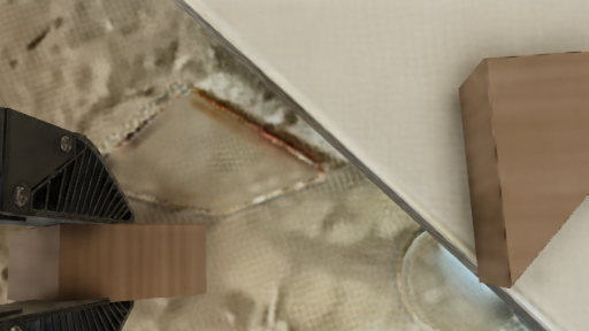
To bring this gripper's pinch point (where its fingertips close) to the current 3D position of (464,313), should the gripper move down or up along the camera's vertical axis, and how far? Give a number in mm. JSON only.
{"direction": "down", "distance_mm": 21}

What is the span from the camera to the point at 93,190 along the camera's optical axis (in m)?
0.164

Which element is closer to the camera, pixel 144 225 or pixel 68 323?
pixel 68 323

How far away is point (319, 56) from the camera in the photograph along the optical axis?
15.1 cm

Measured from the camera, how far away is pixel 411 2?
0.498ft

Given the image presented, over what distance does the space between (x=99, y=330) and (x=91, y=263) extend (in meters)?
0.020

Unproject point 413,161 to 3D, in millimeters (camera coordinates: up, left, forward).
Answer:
(1, -31, 145)

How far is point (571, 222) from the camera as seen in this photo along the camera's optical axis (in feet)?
0.463

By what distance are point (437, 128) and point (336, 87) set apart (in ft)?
0.094

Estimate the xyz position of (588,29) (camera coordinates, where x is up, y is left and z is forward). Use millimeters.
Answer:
(36, -78, 148)

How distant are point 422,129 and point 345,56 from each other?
28mm

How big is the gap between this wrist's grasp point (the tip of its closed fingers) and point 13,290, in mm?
32

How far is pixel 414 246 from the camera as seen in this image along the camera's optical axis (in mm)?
210

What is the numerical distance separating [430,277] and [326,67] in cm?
9.6

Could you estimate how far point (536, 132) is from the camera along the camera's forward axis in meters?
0.120

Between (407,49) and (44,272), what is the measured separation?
0.125m

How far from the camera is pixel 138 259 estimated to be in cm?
17.8

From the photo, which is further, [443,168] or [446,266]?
[446,266]

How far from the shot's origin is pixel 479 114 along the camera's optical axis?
0.130 meters

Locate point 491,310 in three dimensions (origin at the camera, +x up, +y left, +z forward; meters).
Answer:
(-0.052, -0.071, 0.202)

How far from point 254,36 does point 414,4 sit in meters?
0.044

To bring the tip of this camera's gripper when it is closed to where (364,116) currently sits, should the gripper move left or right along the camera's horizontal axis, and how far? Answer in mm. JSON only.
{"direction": "right", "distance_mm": 85}

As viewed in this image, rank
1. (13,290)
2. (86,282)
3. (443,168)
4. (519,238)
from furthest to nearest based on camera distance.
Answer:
(13,290), (86,282), (443,168), (519,238)

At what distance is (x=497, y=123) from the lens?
0.121 meters

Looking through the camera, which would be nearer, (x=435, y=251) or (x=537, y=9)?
(x=537, y=9)

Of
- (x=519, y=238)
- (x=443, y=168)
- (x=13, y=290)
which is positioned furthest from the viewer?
(x=13, y=290)

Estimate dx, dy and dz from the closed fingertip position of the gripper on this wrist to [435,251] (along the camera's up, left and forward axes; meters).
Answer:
(0.001, -0.118, 0.015)
